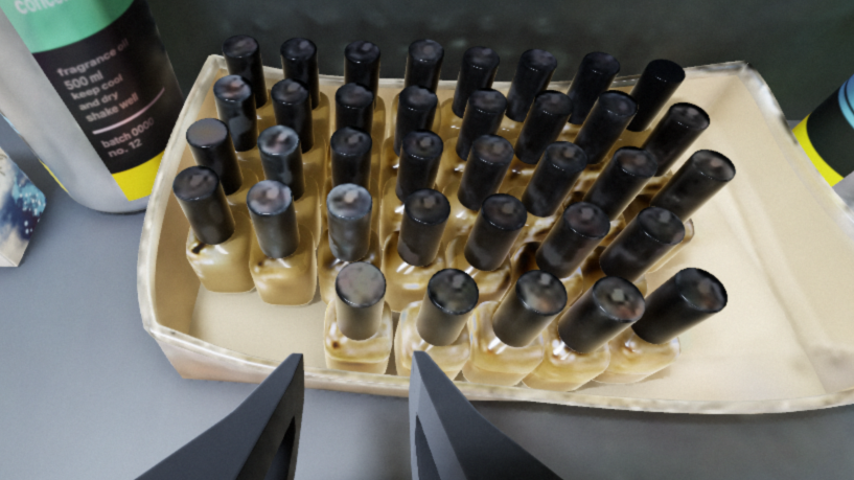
The remaining forward travel before the fingers are even with the spot at (132, 80) is 9.9 cm.
Aiming the tool tip at the spot at (132, 80) without moving forward requires 9.0 cm left and 5.6 cm up.
The spot at (489, 261) lies roughly 7.8 cm from the fingertips.
